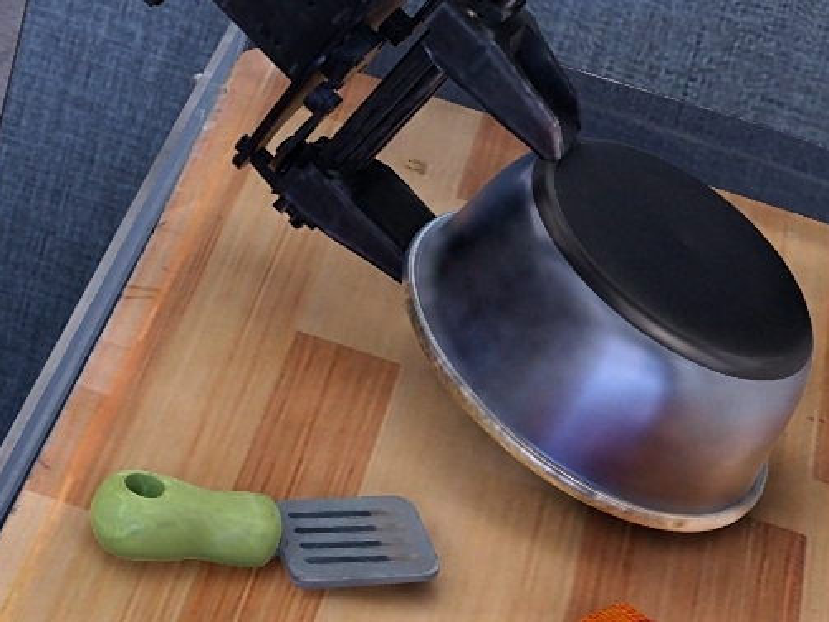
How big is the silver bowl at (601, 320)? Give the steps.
Actual span ≈ 11.1 cm
Edges: (481, 190), (767, 476)
Span in pixels = sqrt((767 - 481)^2 + (476 - 190)^2) = 404 px
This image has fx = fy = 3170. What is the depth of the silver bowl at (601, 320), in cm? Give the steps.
Depth = focal length * actual span / span in pixels = 3170 * 11.1 / 404 = 87.1 cm
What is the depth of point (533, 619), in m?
0.801
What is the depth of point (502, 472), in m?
0.857
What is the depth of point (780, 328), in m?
0.854
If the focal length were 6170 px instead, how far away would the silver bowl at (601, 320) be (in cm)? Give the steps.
Depth = focal length * actual span / span in pixels = 6170 * 11.1 / 404 = 169.5 cm
